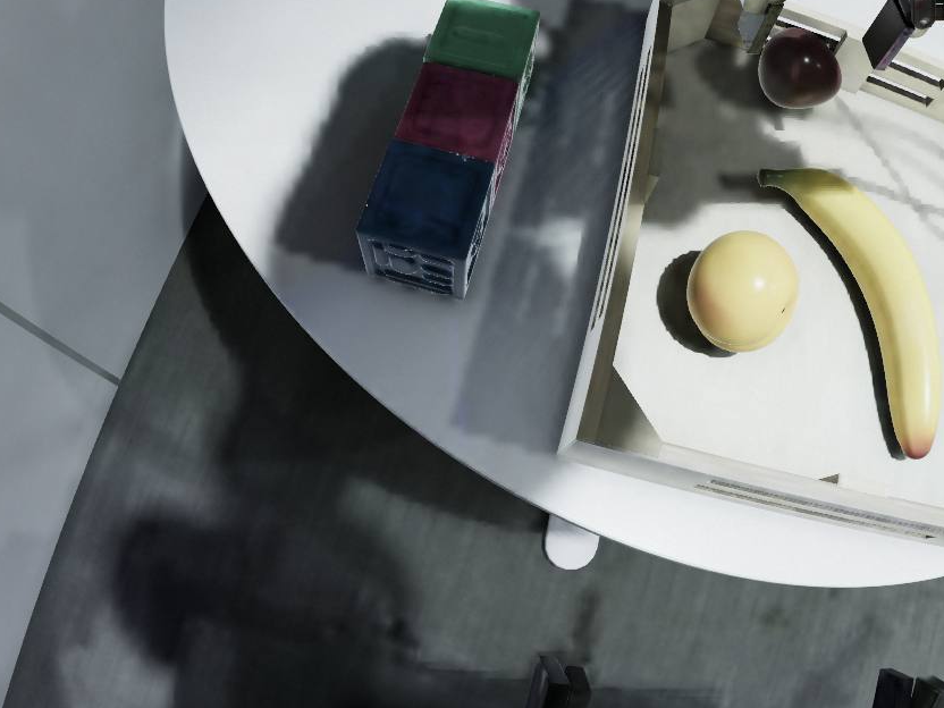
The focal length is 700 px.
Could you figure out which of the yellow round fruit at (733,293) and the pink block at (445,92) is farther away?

The pink block.

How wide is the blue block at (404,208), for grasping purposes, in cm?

6.2 cm.

